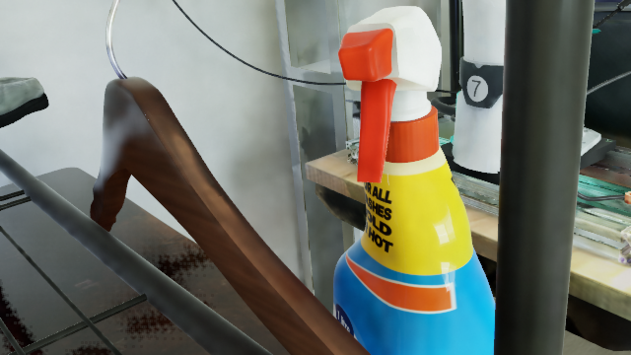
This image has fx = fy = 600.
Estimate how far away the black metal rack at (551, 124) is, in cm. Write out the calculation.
True size ≈ 1.4 cm
Opposite edges: (499, 175), (578, 178)
Apparent size = √((578 − 499)² + (178 − 175)²) = 79 px
Depth = focal length × true size / apparent size = 600 × 1.4 / 79 = 10.6 cm
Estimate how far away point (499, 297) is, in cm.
12.3
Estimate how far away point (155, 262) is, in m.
0.617
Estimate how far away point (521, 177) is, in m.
0.109
